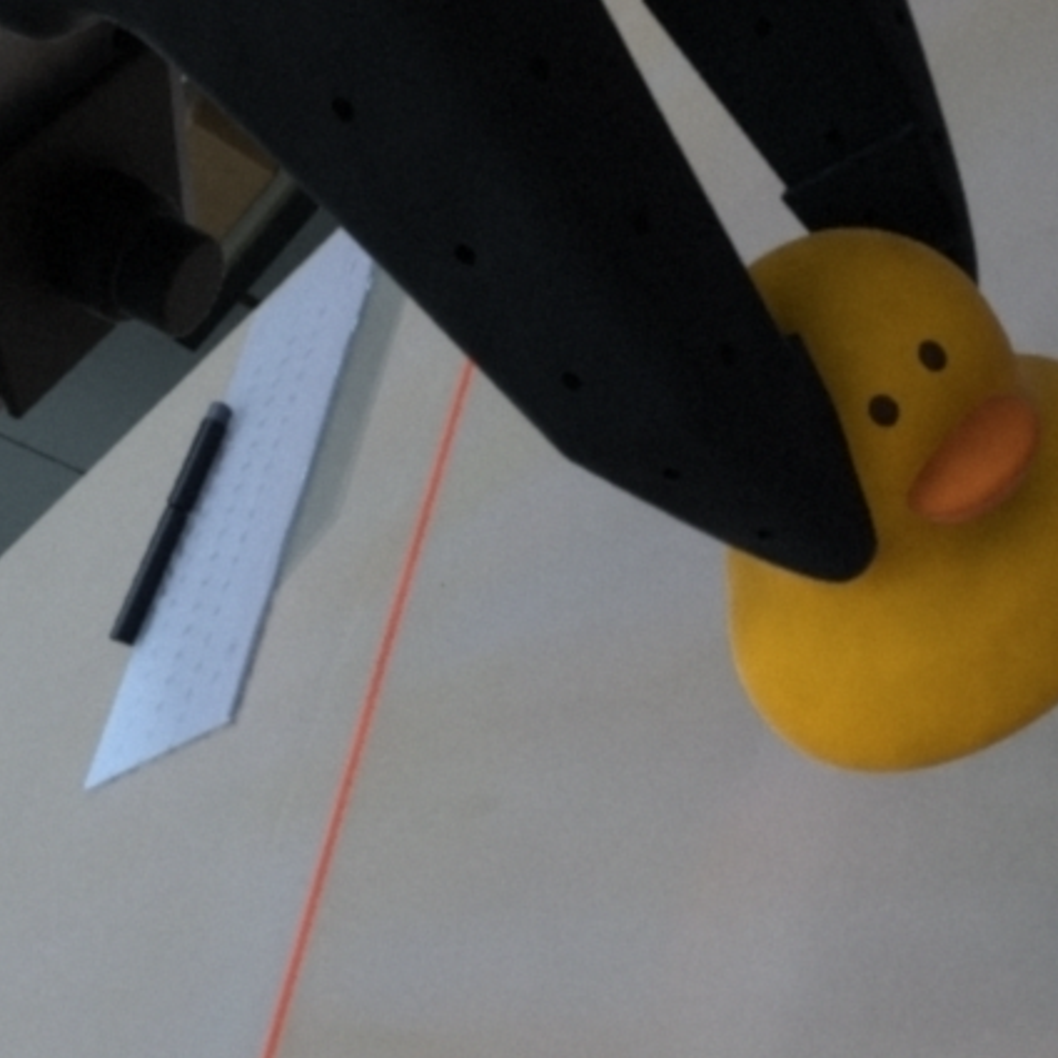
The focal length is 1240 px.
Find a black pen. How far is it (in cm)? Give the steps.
Position in the image: (205, 440)
Edge pixels: (121, 643), (224, 402)
Size in the image = sqrt((224 - 121)**2 + (643 - 402)**2) = 262 px
Actual size ~ 13.8 cm
Depth = focal length * actual size / size in the image = 1240 * 13.8 / 262 = 65.3 cm
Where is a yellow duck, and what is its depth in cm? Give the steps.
Position in the image: (1019, 515)
Edge pixels: (935, 765), (970, 279)
Size in the image = sqrt((970 - 935)**2 + (765 - 279)**2) = 487 px
Actual size ~ 4.0 cm
Depth = focal length * actual size / size in the image = 1240 * 4.0 / 487 = 10.2 cm
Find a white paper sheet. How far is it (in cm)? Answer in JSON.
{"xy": [178, 692], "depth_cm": 54.9}
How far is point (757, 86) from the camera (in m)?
0.10
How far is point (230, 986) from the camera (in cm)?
38.9
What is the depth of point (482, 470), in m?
0.40
